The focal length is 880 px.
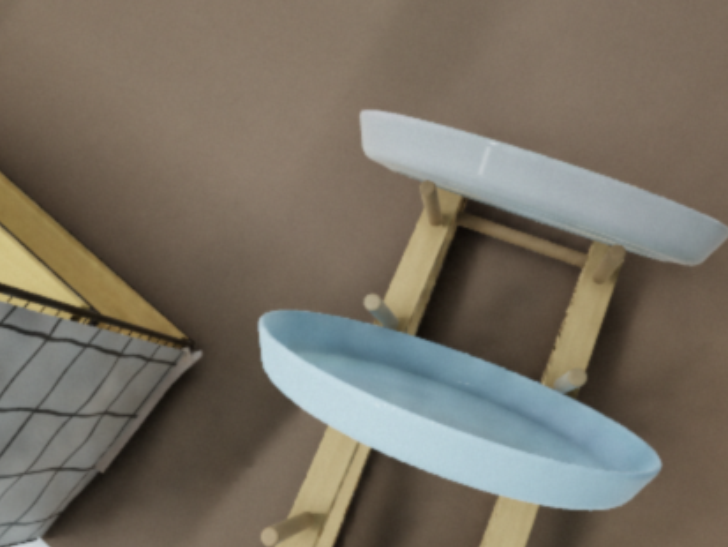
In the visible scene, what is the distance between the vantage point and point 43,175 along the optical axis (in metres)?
0.594

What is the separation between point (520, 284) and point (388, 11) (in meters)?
0.200

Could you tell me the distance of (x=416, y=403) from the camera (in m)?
0.409

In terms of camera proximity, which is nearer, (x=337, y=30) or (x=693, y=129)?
(x=693, y=129)

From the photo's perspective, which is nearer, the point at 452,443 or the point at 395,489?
the point at 452,443

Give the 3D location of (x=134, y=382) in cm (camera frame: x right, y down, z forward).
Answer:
(-13.3, 6.3, 50.5)

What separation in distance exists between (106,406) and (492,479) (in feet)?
0.868

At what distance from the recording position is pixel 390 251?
55.2 cm

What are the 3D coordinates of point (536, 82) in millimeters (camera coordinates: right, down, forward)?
(109, -120, 558)

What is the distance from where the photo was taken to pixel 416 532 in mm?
520

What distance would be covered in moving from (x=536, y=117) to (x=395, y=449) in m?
0.303

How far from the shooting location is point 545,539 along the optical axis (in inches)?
20.05

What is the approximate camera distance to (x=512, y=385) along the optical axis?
1.562 feet

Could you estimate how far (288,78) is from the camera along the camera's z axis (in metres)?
0.582

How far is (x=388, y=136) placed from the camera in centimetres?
39.1

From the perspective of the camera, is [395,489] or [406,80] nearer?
[395,489]

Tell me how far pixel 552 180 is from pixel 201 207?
0.288 meters
